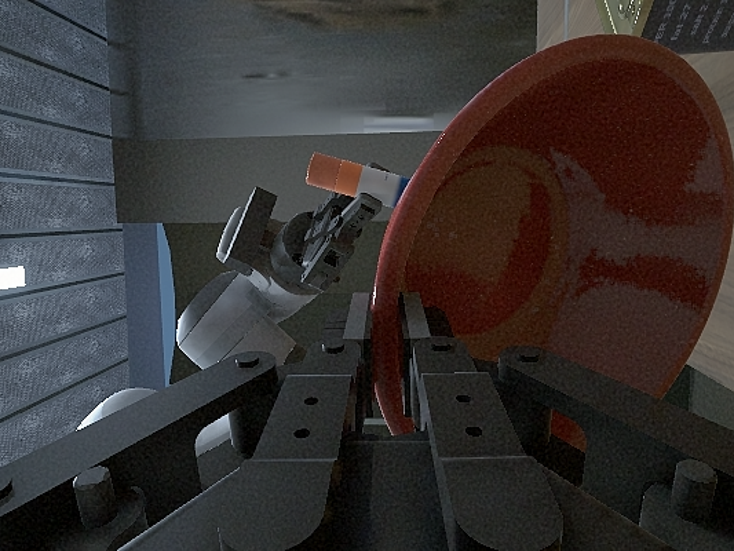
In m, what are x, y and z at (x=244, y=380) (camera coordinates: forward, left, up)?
(0.101, 0.025, -0.021)

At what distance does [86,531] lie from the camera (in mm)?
75

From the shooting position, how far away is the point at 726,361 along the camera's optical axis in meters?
0.317

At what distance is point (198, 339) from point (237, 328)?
0.042 metres

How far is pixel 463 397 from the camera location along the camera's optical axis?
0.275 feet

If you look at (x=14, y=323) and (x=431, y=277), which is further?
(x=14, y=323)

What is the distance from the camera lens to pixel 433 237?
203 mm

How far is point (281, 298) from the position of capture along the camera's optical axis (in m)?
0.563

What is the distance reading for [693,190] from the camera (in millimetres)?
198

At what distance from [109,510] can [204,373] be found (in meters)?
0.033

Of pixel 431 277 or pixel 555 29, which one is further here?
pixel 555 29

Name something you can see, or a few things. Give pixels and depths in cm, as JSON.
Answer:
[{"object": "glue stick", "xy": [347, 182], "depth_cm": 41.0}]

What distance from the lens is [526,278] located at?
0.766 ft

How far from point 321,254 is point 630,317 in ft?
0.893

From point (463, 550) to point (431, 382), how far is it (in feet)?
0.117

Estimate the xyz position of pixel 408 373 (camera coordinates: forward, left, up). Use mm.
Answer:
(123, -10, -24)

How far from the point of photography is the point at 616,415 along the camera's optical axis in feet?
0.279
